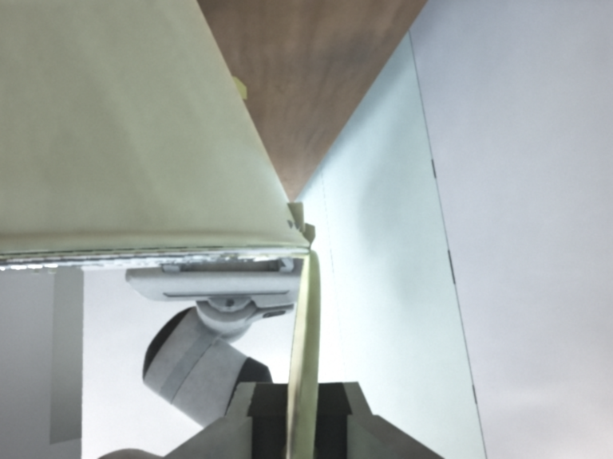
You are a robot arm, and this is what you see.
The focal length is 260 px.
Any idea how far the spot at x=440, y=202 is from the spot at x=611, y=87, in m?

About 0.138 m

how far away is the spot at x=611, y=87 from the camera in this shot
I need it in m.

About 0.140 m

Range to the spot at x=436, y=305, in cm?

About 28.5 cm

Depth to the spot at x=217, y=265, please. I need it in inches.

About 11.2 in

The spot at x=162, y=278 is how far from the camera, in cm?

About 25.7 cm

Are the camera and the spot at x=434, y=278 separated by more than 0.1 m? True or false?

True

